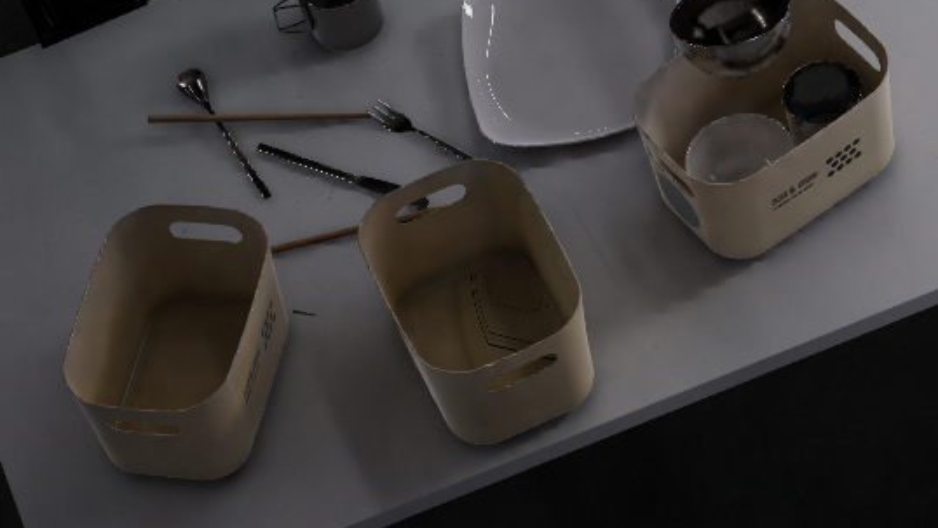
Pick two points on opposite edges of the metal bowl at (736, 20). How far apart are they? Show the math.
Actual size ≈ 12.0 cm
Edge pixels: (671, 28), (789, 28)
Apparent size = 789 − 671 = 118 px
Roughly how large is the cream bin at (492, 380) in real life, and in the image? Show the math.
Actual size ≈ 27.9 cm
Edge pixels: (424, 176), (546, 421)
Apparent size = √((546 − 424)² + (421 − 176)²) = 274 px
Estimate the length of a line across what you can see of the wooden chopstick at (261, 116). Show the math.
Actual size ≈ 23.5 cm
Edge pixels: (148, 119), (369, 114)
Apparent size = √((369 − 148)² + (119 − 114)²) = 221 px
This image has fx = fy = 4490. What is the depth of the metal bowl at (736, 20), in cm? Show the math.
Distance from the camera = focal length × actual size / apparent size = 4490 × 12.0 / 118 = 456.6 cm
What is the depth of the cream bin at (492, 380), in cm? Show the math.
Distance from the camera = focal length × actual size / apparent size = 4490 × 27.9 / 274 = 457.2 cm
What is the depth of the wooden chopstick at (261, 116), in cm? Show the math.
Distance from the camera = focal length × actual size / apparent size = 4490 × 23.5 / 221 = 477.4 cm
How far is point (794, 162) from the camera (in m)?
4.458
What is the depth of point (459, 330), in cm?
455.2
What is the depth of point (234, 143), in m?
4.730
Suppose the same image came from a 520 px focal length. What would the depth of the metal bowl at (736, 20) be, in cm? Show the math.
Distance from the camera = focal length × actual size / apparent size = 520 × 12.0 / 118 = 52.9 cm
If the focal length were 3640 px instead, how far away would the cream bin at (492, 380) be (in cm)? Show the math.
Distance from the camera = focal length × actual size / apparent size = 3640 × 27.9 / 274 = 370.6 cm
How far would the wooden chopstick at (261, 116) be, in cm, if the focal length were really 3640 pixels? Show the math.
Distance from the camera = focal length × actual size / apparent size = 3640 × 23.5 / 221 = 387.1 cm
